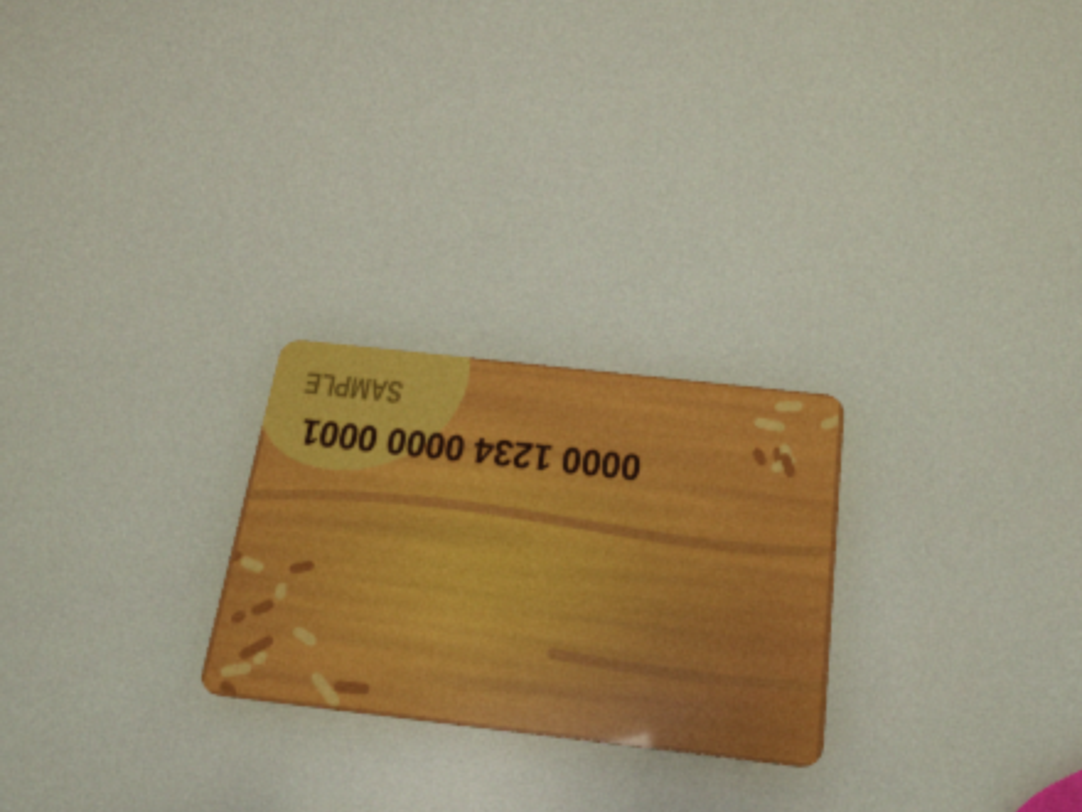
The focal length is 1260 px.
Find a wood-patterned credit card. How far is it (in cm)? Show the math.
Pixel: (426, 540)
Opposite edges: (241, 513), (833, 583)
Size in pixels = sqrt((833 - 241)**2 + (583 - 513)**2) = 596 px
True size ~ 8.7 cm
Distance = focal length * true size / size in pixels = 1260 * 8.7 / 596 = 18.4 cm
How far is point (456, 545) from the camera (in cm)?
18.3
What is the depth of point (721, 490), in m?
0.185
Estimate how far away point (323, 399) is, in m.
0.192
